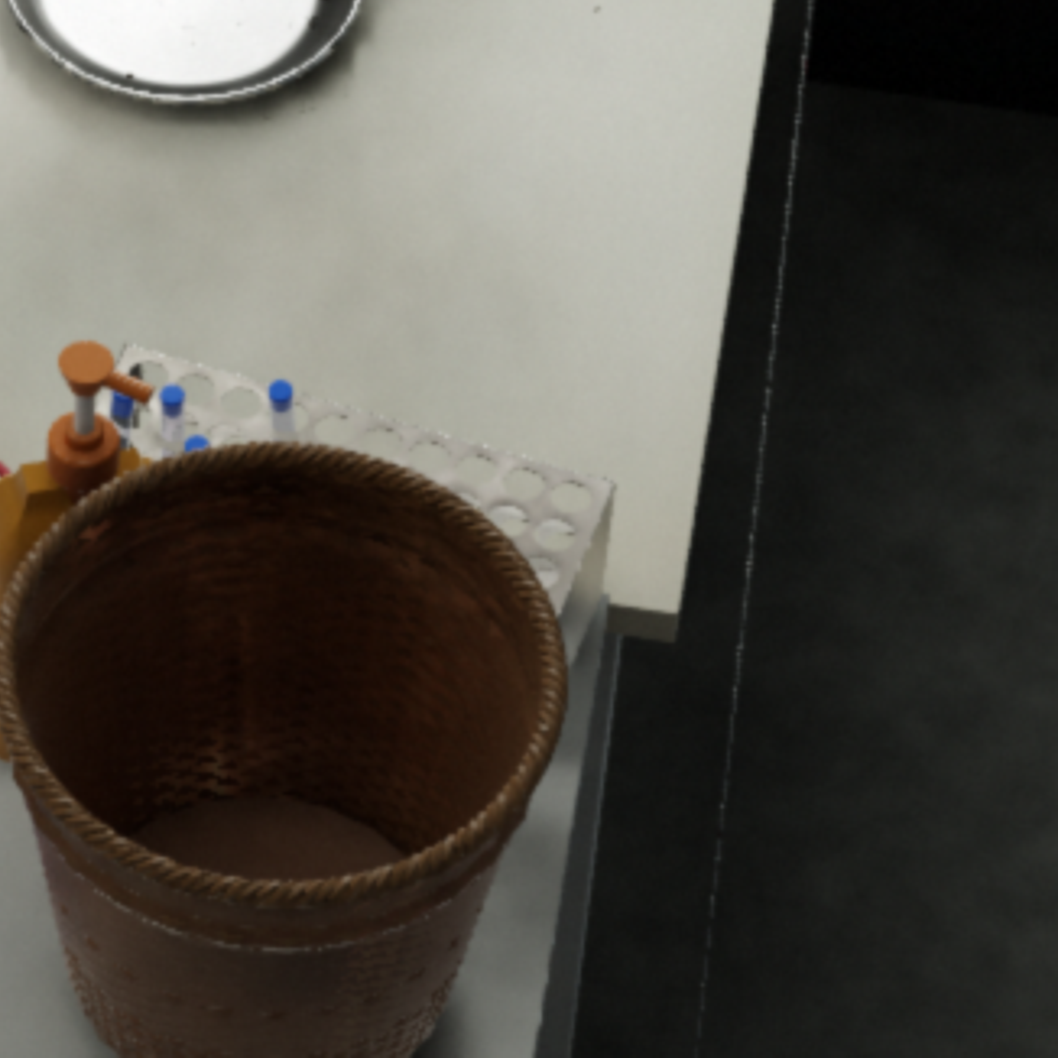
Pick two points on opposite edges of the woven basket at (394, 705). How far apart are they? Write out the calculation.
Physical span: about 25.9 cm
Opposite edges: (7, 749), (554, 749)
Span in pixels = 554 - 7 = 547 px
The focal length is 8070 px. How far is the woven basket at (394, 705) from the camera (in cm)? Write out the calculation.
Distance = focal length * physical span / span in pixels = 8070 * 25.9 / 547 = 382.1 cm
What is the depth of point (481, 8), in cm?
445.5
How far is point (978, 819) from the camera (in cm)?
505.0
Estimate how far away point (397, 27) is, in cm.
444.4
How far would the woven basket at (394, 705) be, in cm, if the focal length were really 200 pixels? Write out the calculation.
Distance = focal length * physical span / span in pixels = 200 * 25.9 / 547 = 9.5 cm
